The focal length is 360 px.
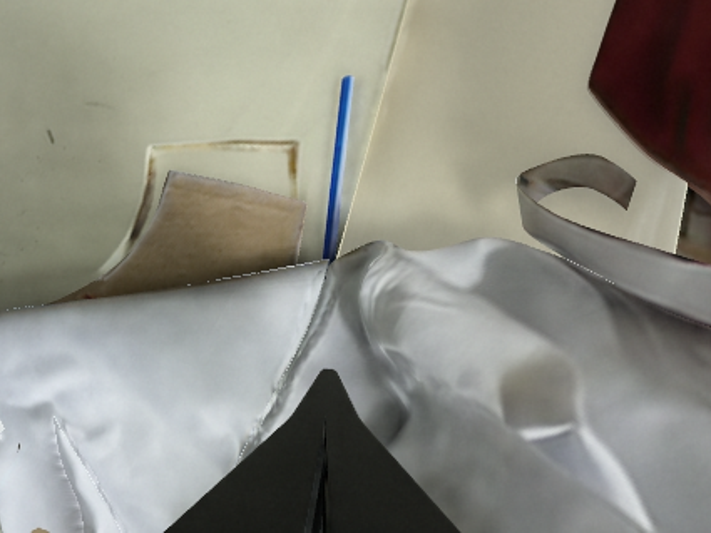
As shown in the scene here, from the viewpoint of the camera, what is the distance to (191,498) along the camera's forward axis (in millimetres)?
152

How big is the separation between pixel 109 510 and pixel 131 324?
81mm

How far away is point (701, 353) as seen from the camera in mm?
107

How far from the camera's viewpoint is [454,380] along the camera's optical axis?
0.12 metres

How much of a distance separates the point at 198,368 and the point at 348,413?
3.86 inches

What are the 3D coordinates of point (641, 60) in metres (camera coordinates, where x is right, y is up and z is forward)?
(0.129, 0.093, 0.168)

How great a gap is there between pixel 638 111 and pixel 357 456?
198 mm

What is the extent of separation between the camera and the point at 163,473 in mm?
152

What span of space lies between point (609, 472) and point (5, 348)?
0.748ft

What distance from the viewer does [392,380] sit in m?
0.15

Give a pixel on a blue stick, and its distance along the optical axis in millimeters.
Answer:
[343,121], 179 millimeters

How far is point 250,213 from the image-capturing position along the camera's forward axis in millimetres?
176

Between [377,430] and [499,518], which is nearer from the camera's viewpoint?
[499,518]

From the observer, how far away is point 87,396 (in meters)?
0.16

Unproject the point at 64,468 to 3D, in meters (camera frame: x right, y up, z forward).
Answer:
(-0.131, -0.091, 0.160)

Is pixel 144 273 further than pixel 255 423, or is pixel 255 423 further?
pixel 144 273

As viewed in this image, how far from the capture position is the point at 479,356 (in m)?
0.12

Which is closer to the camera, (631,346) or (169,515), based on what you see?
(631,346)
